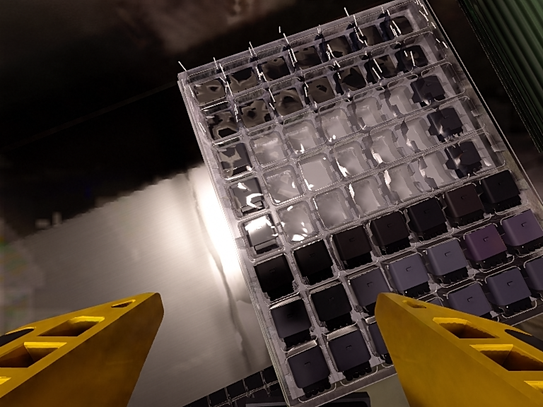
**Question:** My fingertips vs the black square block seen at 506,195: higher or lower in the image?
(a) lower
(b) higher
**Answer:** a

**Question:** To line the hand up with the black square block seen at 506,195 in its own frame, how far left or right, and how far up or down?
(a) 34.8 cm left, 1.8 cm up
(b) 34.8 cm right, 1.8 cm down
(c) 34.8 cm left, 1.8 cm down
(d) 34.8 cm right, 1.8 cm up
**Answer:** b

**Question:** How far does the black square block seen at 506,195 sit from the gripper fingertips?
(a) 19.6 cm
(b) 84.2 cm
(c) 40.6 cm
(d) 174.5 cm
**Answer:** c

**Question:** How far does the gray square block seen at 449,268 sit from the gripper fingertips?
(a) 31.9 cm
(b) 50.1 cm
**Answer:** a

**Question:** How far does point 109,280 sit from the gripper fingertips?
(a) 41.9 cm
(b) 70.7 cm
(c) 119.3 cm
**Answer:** a

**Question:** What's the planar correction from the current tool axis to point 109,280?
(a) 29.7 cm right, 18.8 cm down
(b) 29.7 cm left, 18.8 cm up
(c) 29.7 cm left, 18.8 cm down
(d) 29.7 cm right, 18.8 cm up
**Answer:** c

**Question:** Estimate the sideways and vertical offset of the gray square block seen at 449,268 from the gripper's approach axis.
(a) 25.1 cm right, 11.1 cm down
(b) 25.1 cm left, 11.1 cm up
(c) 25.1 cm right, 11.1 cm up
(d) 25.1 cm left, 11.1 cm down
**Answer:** a

